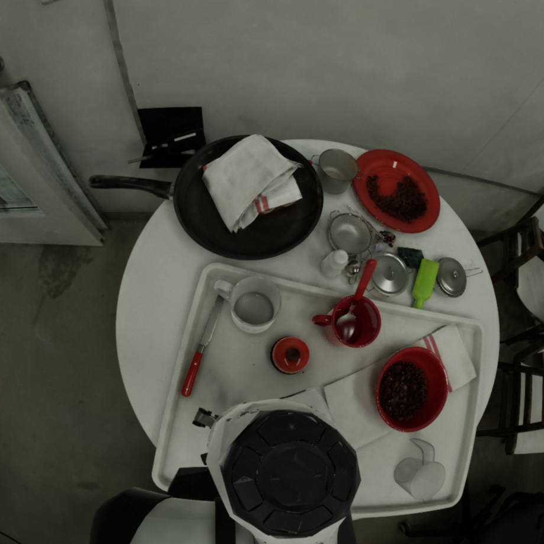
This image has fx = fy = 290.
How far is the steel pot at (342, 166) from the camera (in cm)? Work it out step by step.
Physical span ≈ 10.4 cm
Edges: (329, 149), (346, 190)
Span in pixels = sqrt((346 - 329)^2 + (190 - 149)^2) = 44 px
Depth = focal length * physical span / span in pixels = 290 * 10.4 / 44 = 68.5 cm
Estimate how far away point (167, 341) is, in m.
0.480
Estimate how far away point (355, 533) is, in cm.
84.6
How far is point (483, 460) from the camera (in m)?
1.043
